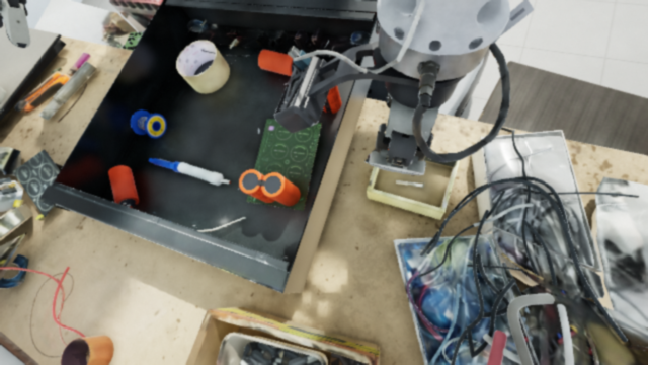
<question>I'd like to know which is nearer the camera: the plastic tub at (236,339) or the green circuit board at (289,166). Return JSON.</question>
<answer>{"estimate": "plastic tub"}</answer>
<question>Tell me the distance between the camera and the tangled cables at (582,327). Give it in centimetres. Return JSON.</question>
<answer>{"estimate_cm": 30.8}</answer>
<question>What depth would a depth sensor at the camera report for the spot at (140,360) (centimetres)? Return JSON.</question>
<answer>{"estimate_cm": 45.2}</answer>
